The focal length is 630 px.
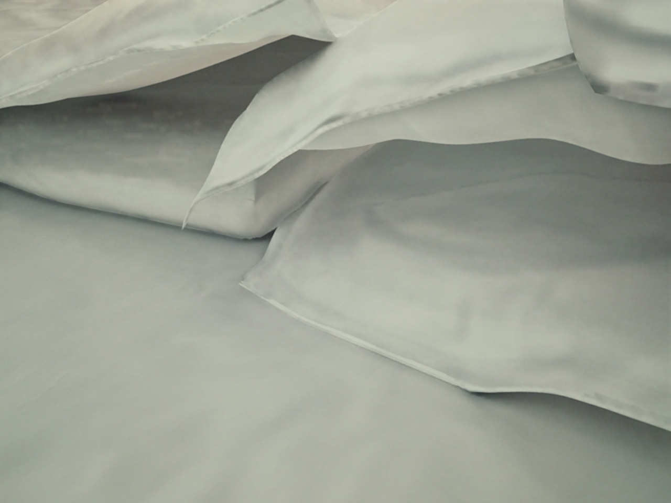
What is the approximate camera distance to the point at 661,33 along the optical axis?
227mm

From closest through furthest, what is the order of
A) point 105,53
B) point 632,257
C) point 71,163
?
point 632,257
point 105,53
point 71,163

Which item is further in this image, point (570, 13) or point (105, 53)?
point (105, 53)

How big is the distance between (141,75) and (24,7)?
2.655ft

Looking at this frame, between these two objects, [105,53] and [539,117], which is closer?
[539,117]

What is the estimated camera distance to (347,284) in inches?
19.12

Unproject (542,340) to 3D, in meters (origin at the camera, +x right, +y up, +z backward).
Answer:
(0.134, -0.058, -0.405)

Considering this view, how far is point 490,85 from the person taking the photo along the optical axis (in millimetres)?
316

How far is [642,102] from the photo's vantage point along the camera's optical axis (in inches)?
9.55

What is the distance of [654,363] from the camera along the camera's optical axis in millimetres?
368

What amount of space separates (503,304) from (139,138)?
1.204 ft

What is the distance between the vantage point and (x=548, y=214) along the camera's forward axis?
0.439m

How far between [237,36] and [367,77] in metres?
0.113

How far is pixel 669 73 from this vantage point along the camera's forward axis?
232 millimetres

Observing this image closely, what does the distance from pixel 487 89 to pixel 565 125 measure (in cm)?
4.3

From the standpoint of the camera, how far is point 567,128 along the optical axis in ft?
0.999

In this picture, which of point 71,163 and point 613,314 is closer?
point 613,314

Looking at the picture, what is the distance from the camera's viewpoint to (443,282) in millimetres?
447

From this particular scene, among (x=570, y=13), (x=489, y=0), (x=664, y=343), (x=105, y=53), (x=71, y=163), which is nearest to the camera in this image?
(x=570, y=13)

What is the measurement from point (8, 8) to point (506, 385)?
1.191m

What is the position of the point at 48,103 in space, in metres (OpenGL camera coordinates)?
(-0.295, 0.152, -0.646)

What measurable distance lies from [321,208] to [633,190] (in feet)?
0.784

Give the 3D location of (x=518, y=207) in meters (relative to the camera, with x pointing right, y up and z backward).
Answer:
(0.131, 0.032, -0.449)
